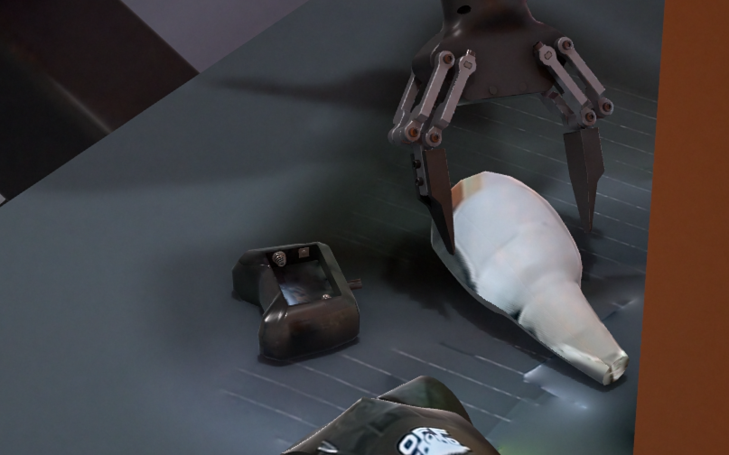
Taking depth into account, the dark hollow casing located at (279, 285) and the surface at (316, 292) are 0.02 m apart.
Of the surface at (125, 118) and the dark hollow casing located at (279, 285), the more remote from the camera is the surface at (125, 118).
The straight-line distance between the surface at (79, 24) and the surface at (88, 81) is 0.05 m.
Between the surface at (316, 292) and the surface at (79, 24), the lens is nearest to the surface at (316, 292).
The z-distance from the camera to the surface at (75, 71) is 1.52 m.
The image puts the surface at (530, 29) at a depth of 1.19 m.
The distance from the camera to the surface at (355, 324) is 1.17 m.
